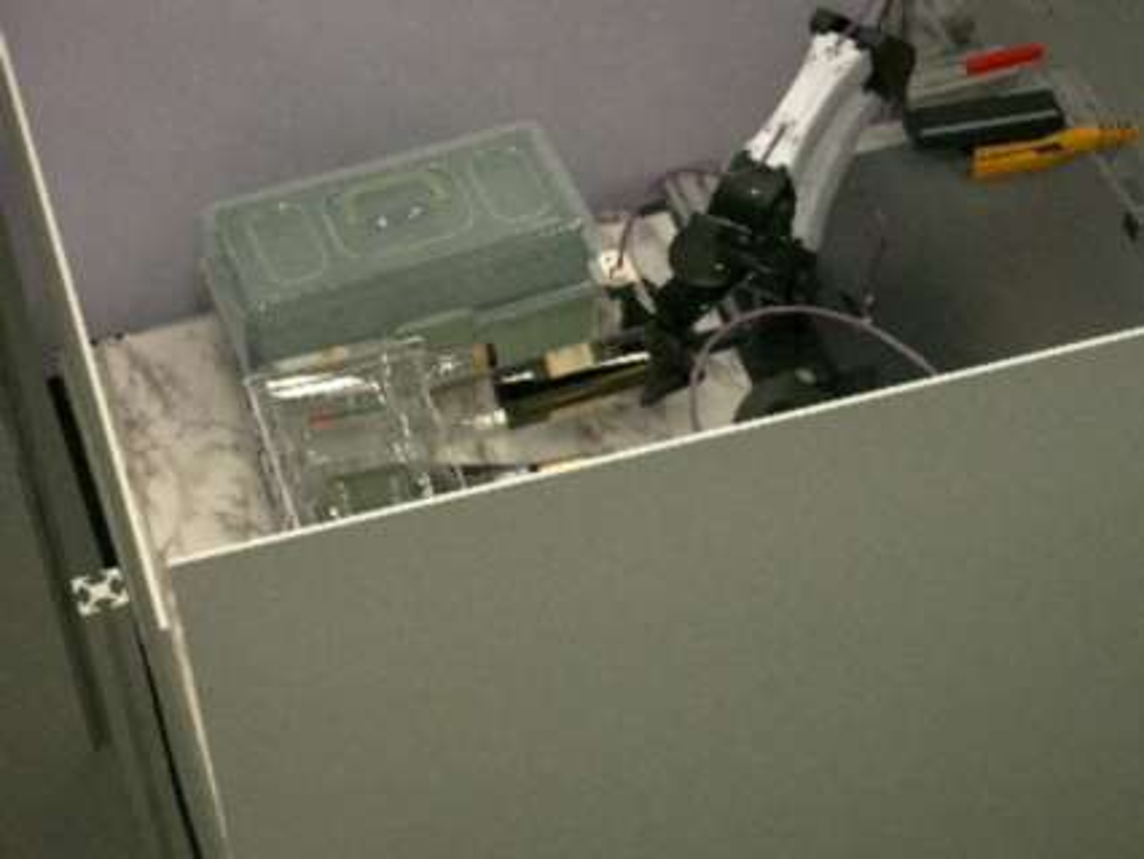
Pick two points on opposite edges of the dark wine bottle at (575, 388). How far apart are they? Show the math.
True span ≈ 7.3 cm
Endpoints: (565, 349), (582, 412)
Span in pixels = √((582 − 565)² + (412 − 349)²) = 65 px
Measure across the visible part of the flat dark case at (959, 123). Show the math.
True span ≈ 20.2 cm
Endpoints: (905, 132), (1060, 108)
Span in pixels = √((1060 − 905)² + (132 − 108)²) = 157 px
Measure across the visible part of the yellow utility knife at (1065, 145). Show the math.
True span ≈ 24.9 cm
Endpoints: (953, 169), (1138, 131)
Span in pixels = √((1138 − 953)² + (169 − 131)²) = 189 px
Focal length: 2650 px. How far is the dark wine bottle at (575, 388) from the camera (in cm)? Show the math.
Distance from the camera = focal length × true span ÷ span in pixels = 2650 × 7.3 ÷ 65 = 297.6 cm
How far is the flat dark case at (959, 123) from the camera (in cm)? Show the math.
Distance from the camera = focal length × true span ÷ span in pixels = 2650 × 20.2 ÷ 157 = 341.0 cm
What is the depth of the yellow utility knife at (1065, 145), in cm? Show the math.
Distance from the camera = focal length × true span ÷ span in pixels = 2650 × 24.9 ÷ 189 = 349.1 cm
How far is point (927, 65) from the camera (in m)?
3.470
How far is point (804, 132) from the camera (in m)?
2.900
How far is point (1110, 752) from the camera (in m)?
2.248
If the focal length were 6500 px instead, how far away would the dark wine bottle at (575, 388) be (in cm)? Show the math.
Distance from the camera = focal length × true span ÷ span in pixels = 6500 × 7.3 ÷ 65 = 730.0 cm
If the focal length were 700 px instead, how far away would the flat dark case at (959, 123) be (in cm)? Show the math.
Distance from the camera = focal length × true span ÷ span in pixels = 700 × 20.2 ÷ 157 = 90.1 cm
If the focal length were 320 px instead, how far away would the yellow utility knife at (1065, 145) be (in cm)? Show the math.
Distance from the camera = focal length × true span ÷ span in pixels = 320 × 24.9 ÷ 189 = 42.2 cm
